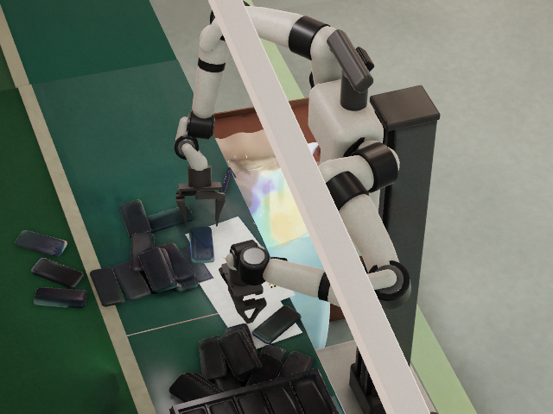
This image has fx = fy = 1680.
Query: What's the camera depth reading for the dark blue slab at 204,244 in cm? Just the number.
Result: 401
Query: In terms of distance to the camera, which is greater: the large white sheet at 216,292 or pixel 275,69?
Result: pixel 275,69
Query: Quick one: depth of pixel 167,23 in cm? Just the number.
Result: 588
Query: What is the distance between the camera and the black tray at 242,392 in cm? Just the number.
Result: 359
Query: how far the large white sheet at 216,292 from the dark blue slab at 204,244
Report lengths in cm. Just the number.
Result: 15
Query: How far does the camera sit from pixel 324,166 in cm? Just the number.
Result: 352
